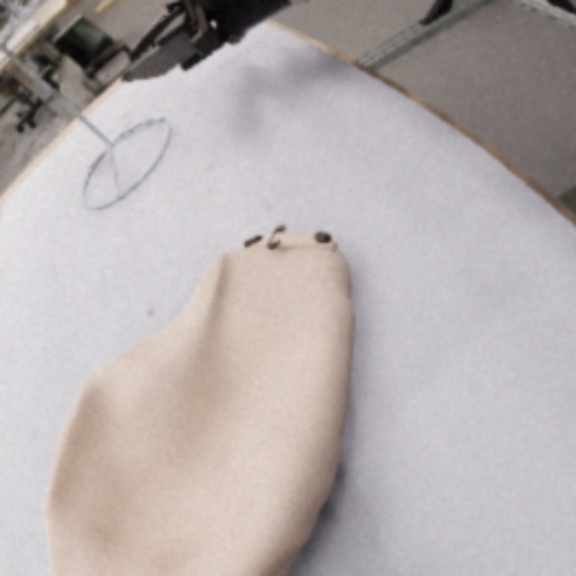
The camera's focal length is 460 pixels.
distant one of the beige cloth hat located at (235, 387), point (265, 546): The beige cloth hat located at (235, 387).
distant one of point (299, 488), point (168, 140): Point (168, 140).
distant one of point (243, 274), point (246, 486): Point (243, 274).
distant one of point (332, 318), point (224, 574): Point (332, 318).
